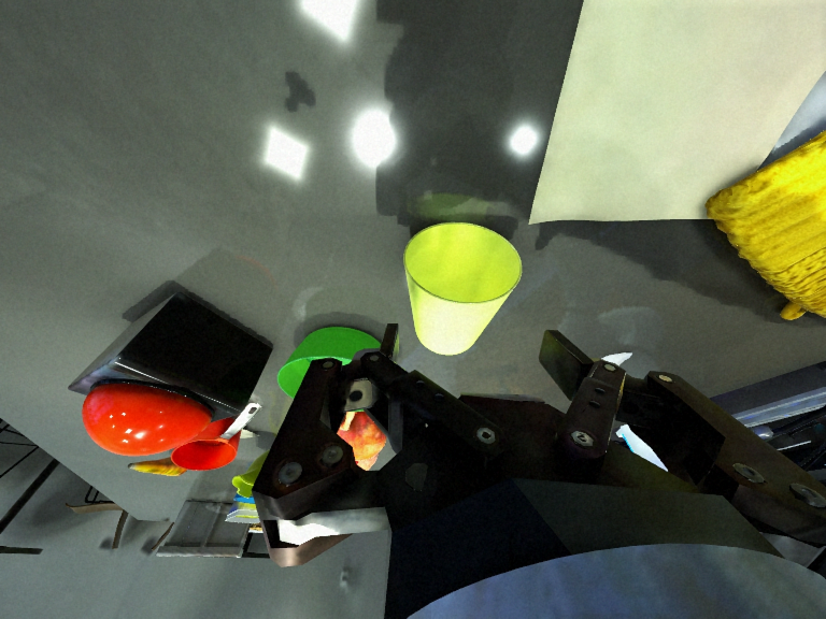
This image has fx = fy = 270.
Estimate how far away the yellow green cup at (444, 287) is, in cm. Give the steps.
Real size ~ 9.1 cm
Edges: (415, 327), (488, 229)
Size in pixels = sqrt((488 - 415)**2 + (327 - 229)**2) = 122 px
Distance = focal length * real size / size in pixels = 270 * 9.1 / 122 = 20.1 cm
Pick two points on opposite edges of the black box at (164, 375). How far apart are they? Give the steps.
Real size ~ 11.7 cm
Edges: (122, 332), (210, 422)
Size in pixels = sqrt((210 - 122)**2 + (422 - 332)**2) = 126 px
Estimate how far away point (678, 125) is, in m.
0.150
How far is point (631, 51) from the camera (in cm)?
13.0
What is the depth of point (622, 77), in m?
0.137
